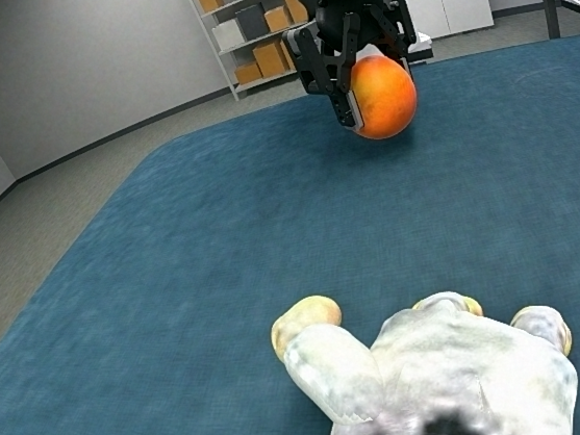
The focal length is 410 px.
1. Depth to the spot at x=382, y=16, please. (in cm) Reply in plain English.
Somewhere near 33.4 cm.
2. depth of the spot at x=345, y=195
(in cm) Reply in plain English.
36.7 cm.
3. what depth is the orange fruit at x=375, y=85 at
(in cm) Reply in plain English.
Somewhere near 34.0 cm.
